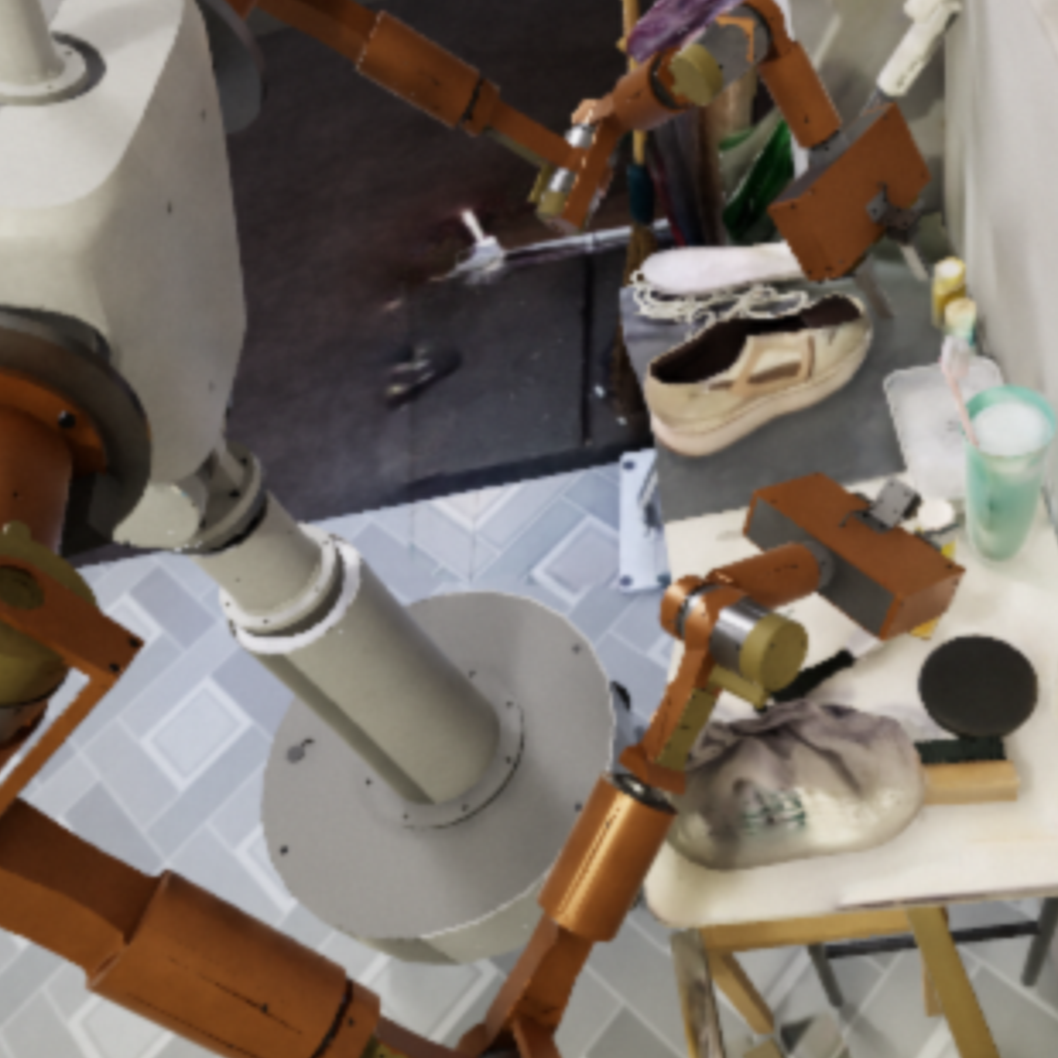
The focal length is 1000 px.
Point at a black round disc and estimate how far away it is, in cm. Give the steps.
Pixel: (974, 676)
Opposite edges: (917, 690), (1037, 680)
Span in pixels = √((1037 - 917)² + (690 - 680)²) = 120 px
True span ≈ 9.8 cm
Distance from the camera = focal length × true span / span in pixels = 1000 × 9.8 / 120 = 81.7 cm
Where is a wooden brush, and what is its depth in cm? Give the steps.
Pixel: (967, 782)
Opposite edges: (924, 773), (1012, 767)
Span in pixels = √((1012 - 924)² + (773 - 767)²) = 88 px
True span ≈ 6.8 cm
Distance from the camera = focal length × true span / span in pixels = 1000 × 6.8 / 88 = 77.3 cm
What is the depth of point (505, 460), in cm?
237.4
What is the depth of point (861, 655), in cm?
92.5
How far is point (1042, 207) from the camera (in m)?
0.818
